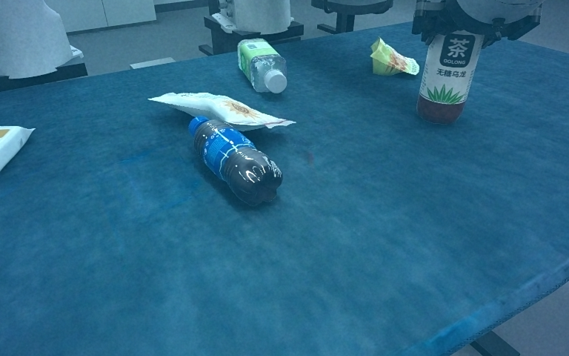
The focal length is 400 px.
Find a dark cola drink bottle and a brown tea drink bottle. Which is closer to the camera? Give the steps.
Dark cola drink bottle: pixel (241, 173), depth: about 40.7 cm
Brown tea drink bottle: pixel (449, 55), depth: about 53.1 cm
Depths: 40.7 < 53.1
Closer: dark cola drink bottle
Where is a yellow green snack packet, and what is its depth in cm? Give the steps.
Pixel: (382, 52)
Edges: (384, 75), (398, 53)
Span in pixels = sqrt((398 - 384)^2 + (75 - 53)^2) = 26 px
Physical span: about 5.2 cm
Distance = focal length * physical span / span in pixels = 400 * 5.2 / 26 = 80.0 cm
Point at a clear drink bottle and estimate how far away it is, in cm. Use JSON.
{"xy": [262, 57], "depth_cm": 66.1}
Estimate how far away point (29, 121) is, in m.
0.596
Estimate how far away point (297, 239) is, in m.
0.394
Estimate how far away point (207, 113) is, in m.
0.545
